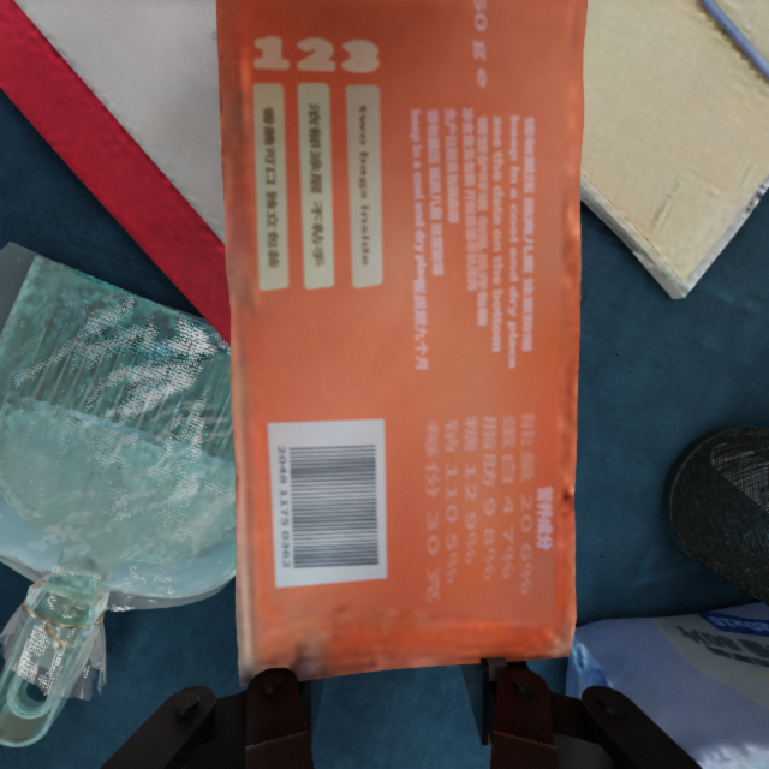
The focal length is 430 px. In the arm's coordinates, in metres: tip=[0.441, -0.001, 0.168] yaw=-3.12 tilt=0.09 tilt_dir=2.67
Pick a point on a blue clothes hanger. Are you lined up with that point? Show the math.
Blue clothes hanger: pixel (763, 65)
Spot straight below the gripper: (377, 513)
Offset right in the picture ~ 0.189 m
Offset up in the picture ~ 0.229 m
Picture right, in the arm's axes = (cos(yaw), sin(yaw)) = (cos(-3.12), sin(-3.12)) = (-1.000, -0.022)
Picture up, in the arm's axes = (-sin(yaw), cos(yaw)) = (0.022, -1.000)
Move = offset right * picture right + offset up * picture up = 0.189 * (-1.000, -0.022) + 0.229 * (0.022, -1.000) = (-0.184, -0.233) m
New position = tip + move = (0.441, -0.001) + (-0.184, -0.233) = (0.257, -0.234) m
Distance to move = sqrt((-0.184)**2 + (-0.233)**2) = 0.297 m
Lined up (within 0.02 m)? 0.297 >= 0.02, so no
